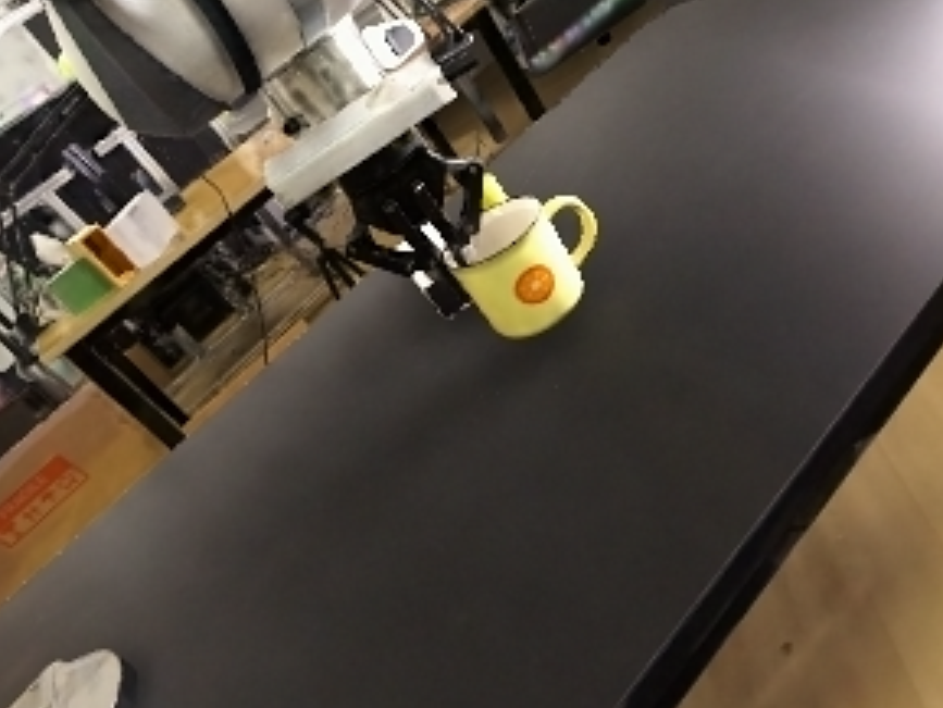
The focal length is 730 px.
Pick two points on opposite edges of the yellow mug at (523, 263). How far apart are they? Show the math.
Actual span ≈ 12.3 cm
Edges: (476, 299), (590, 214)
Span in the image = √((590 - 476)² + (299 - 214)²) = 142 px
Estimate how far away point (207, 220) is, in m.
1.704
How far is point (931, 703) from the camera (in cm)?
90.3
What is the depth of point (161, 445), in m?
1.748
